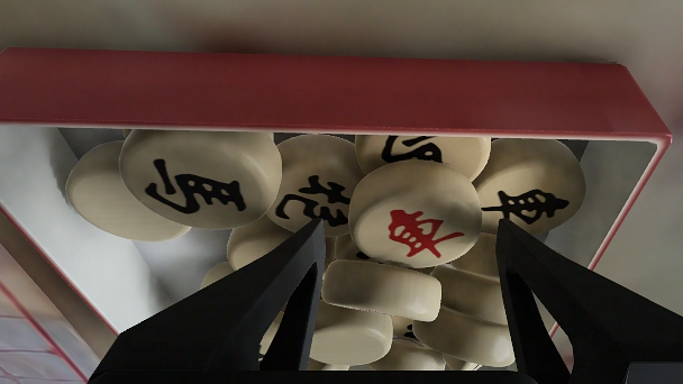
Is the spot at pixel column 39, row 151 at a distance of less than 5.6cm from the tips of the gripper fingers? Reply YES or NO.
NO

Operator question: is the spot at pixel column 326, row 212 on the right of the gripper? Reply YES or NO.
NO

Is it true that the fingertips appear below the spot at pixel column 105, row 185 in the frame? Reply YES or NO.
YES

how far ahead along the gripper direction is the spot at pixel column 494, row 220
18mm

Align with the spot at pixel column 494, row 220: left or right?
right

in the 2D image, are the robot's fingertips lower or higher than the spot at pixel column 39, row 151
lower

